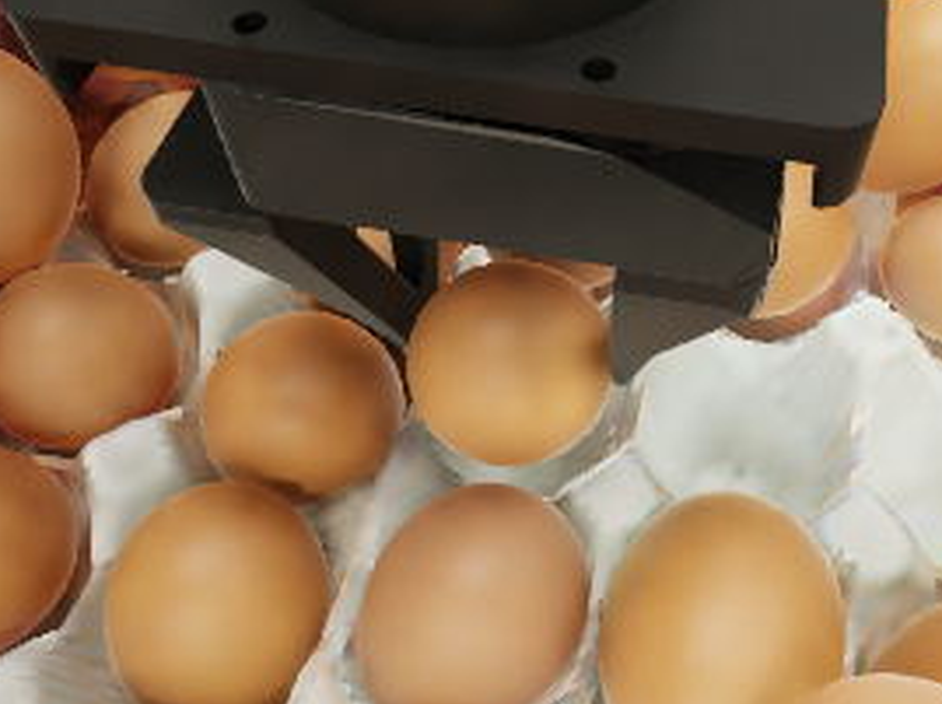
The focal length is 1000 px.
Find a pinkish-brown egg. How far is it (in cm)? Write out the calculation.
Position in the image: (516, 628)
Endpoints: (390, 536), (547, 693)
Size in pixels = sqrt((547 - 390)^2 + (693 - 536)^2) = 222 px
True size: about 4.0 cm
Depth = focal length * true size / size in pixels = 1000 * 4.0 / 222 = 18.0 cm
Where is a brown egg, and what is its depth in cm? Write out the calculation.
Position in the image: (485, 348)
Endpoints: (509, 260), (509, 464)
Size in pixels = 464 - 260 = 204 px
True size: about 3.8 cm
Depth = focal length * true size / size in pixels = 1000 * 3.8 / 204 = 18.6 cm
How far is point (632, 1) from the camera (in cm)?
11.4
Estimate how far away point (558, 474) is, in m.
0.24
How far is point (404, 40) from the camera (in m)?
0.11
